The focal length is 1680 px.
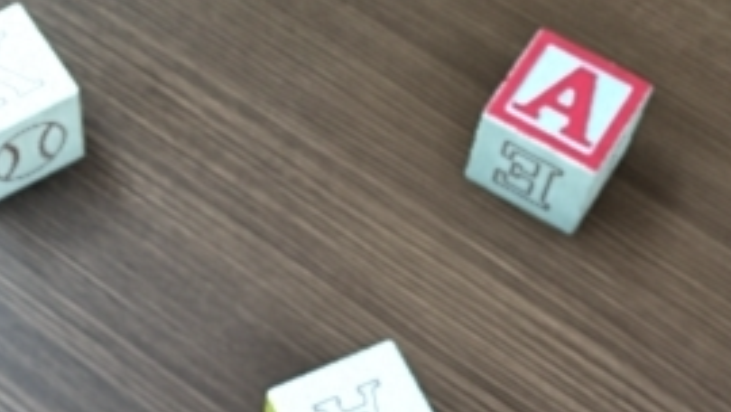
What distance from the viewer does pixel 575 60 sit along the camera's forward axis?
40.8 cm

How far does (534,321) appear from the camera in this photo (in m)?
0.407

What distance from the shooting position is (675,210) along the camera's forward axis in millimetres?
426

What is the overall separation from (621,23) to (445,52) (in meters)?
0.048

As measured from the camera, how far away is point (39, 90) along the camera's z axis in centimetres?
38.7

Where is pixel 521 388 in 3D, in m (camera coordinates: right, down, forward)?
(0.036, 0.043, 0.398)

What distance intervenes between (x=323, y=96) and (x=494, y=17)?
0.053 metres

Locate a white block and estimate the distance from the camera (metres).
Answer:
[25, 109], 0.384 metres

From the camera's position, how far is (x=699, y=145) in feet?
1.431

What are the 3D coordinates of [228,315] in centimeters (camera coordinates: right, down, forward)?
(-3.3, 2.6, 39.9)

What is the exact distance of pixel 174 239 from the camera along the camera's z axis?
0.408 m

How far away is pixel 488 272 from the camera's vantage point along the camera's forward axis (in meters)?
0.412

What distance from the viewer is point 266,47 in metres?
0.438
